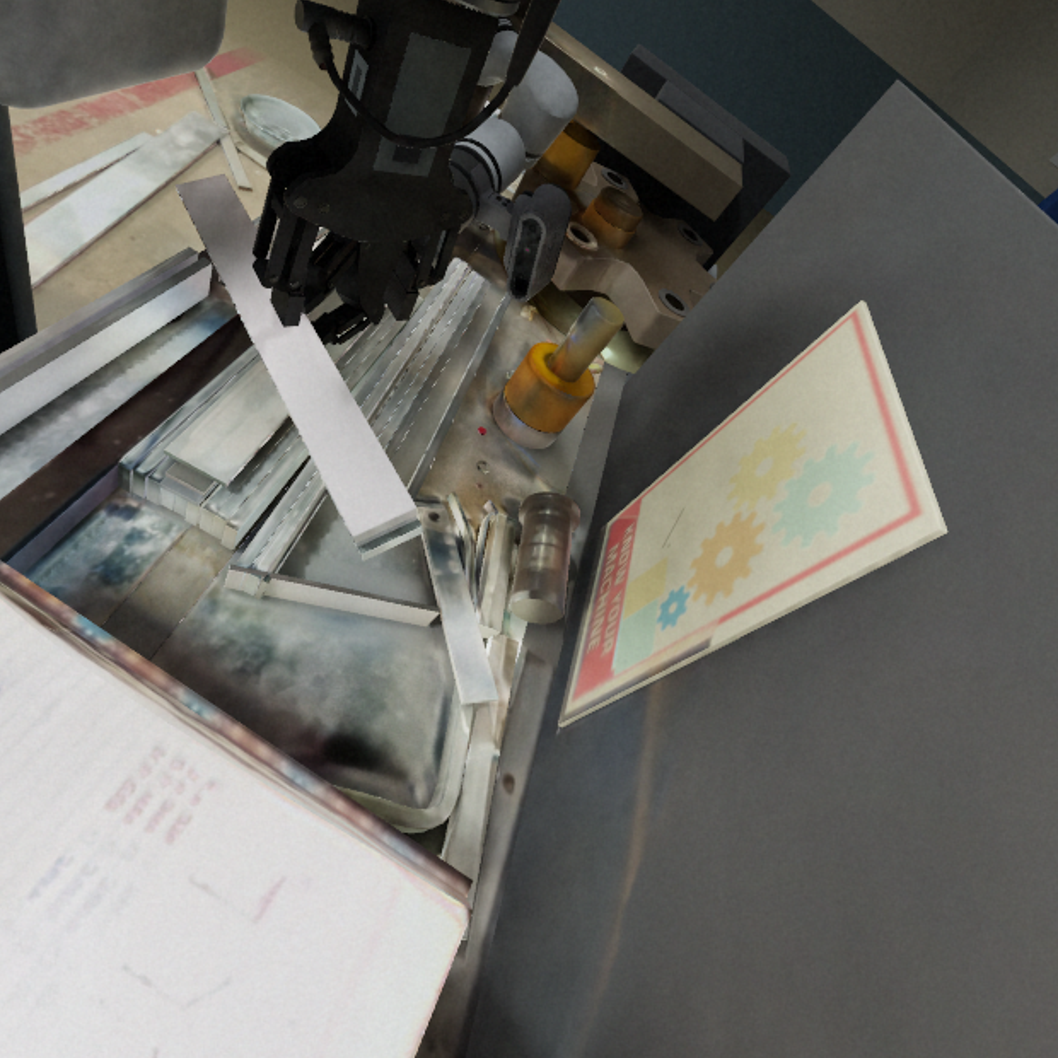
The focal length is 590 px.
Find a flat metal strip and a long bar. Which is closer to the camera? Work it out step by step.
Flat metal strip: pixel (239, 413), depth ≈ 45.9 cm
Long bar: pixel (412, 340), depth ≈ 63.0 cm
Comparison: 45.9 < 63.0
Closer: flat metal strip
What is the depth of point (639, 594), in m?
0.446
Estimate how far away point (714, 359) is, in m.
0.578
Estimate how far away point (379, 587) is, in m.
0.482
